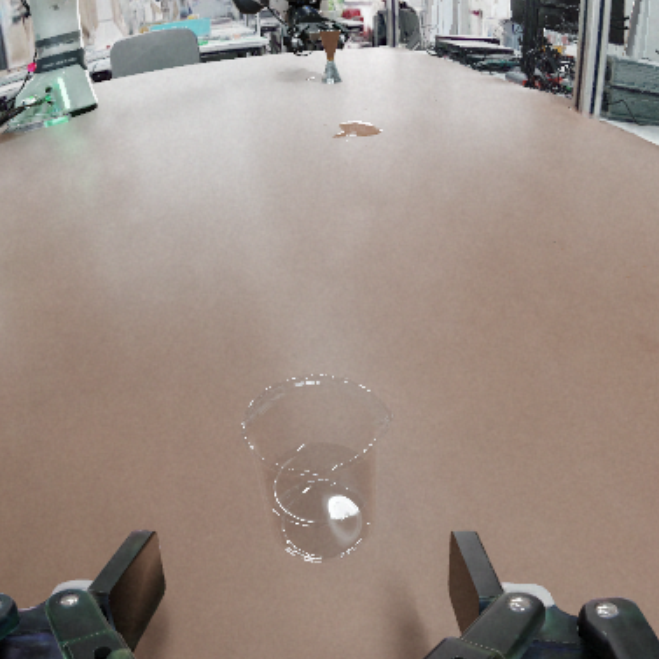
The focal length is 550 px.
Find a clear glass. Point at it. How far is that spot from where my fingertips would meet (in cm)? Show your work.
Where the fingertips would meet: pixel (309, 548), depth ≈ 16.2 cm
Clear glass: pixel (319, 415), depth ≈ 20.8 cm
Forward = object depth − fingertip depth = 20.8 − 16.2 = 4.6 cm
Right of the fingertips ≈ 0.1 cm
Down from the fingertips ≈ -3.8 cm
Straight-line distance = √(forward² + right² + down²) = √(4.6² + 0.1² + (-3.8)²) = 6.0 cm
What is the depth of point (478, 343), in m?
0.312
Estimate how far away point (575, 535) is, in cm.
20.8
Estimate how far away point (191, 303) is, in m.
0.358
